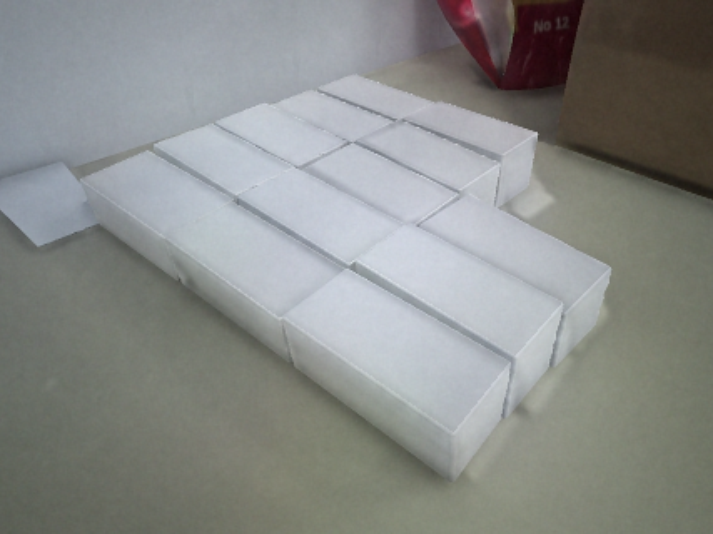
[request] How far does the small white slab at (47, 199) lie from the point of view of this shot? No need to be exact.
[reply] 12 inches.
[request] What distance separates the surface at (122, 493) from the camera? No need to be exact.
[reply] 7 inches.
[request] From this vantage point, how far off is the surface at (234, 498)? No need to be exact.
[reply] 7 inches.
